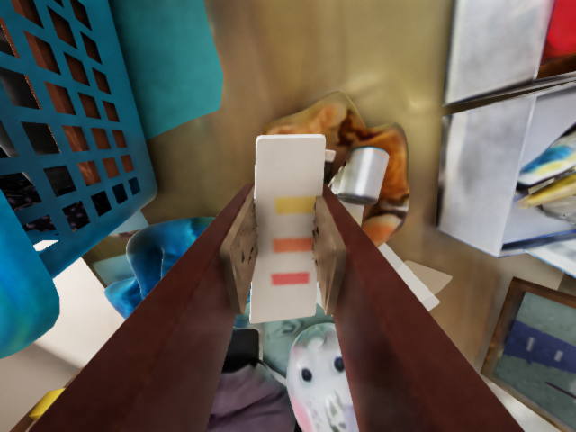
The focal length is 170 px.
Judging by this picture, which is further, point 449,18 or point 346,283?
point 449,18

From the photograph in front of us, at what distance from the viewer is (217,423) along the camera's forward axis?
0.716ft

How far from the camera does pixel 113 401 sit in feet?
0.049

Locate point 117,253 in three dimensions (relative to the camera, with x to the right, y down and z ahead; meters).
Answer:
(-0.192, 0.042, 0.192)

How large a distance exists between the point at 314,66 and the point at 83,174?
18.2cm

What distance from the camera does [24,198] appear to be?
0.126 m

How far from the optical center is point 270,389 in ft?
0.795

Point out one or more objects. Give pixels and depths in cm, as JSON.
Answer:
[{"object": "white rectangular block", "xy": [278, 186], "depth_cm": 5.6}, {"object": "blue plastic basket", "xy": [22, 324], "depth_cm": 6.0}]

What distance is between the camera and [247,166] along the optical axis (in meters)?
0.169

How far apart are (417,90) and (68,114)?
0.248 m

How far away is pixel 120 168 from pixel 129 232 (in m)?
0.099

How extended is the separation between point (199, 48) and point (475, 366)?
596 millimetres

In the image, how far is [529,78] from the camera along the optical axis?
104 mm

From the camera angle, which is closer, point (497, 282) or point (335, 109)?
point (335, 109)

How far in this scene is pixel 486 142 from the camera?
0.443 ft

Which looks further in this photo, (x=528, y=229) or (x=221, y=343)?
(x=528, y=229)

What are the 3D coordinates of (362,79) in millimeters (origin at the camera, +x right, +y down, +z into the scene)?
(65, -120, 150)

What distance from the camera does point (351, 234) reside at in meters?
0.037
